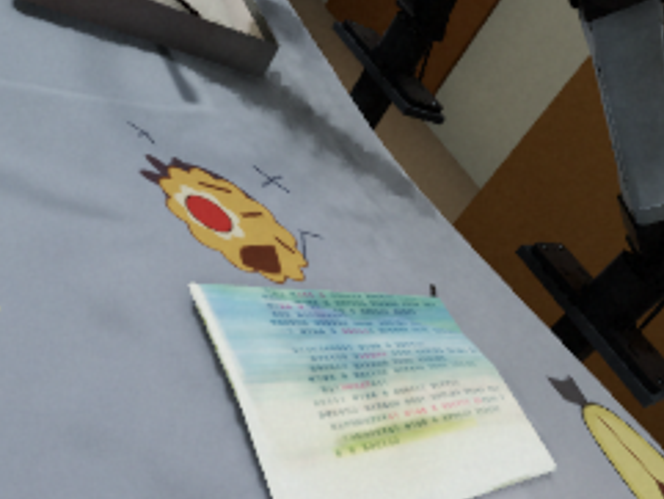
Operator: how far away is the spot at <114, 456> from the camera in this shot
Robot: 22.6 centimetres
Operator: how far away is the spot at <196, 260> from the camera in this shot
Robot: 33.6 centimetres
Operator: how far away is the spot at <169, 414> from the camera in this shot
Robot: 25.0 centimetres
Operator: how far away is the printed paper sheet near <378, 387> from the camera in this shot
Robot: 30.3 centimetres
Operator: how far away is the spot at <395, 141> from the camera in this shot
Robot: 213.1 centimetres
